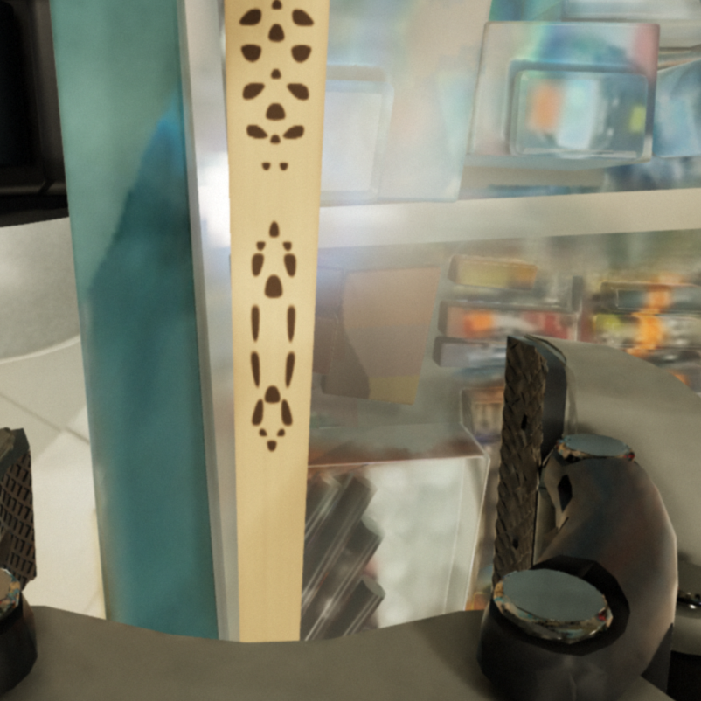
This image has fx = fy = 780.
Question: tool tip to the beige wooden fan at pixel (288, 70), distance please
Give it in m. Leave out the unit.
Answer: 0.077

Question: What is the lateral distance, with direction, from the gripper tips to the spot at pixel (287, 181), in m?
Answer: right by 0.004

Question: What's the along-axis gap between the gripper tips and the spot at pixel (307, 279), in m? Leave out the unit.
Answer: 0.029

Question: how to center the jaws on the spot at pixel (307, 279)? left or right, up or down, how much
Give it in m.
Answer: right by 0.009, then up by 0.027

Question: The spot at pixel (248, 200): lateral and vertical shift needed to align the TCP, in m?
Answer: left by 0.004, then up by 0.044

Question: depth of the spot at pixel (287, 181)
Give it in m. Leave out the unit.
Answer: 0.162

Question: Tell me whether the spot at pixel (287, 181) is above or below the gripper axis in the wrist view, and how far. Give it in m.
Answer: up by 0.048

